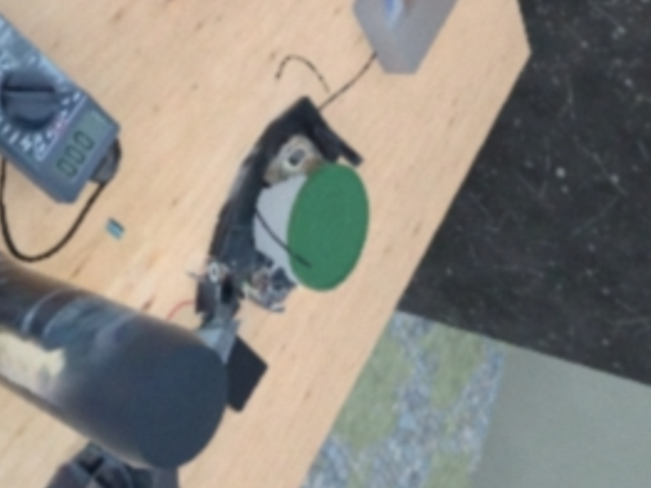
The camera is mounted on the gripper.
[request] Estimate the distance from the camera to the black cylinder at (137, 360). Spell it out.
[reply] thirty-four centimetres
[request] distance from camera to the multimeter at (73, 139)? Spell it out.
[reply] forty-five centimetres
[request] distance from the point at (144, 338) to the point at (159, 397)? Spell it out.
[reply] three centimetres
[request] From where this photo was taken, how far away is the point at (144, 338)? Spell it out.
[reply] thirty-five centimetres
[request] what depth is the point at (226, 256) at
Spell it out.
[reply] sixty-five centimetres
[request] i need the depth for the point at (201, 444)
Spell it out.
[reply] thirty-eight centimetres
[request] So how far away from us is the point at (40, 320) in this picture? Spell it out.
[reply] thirty-eight centimetres
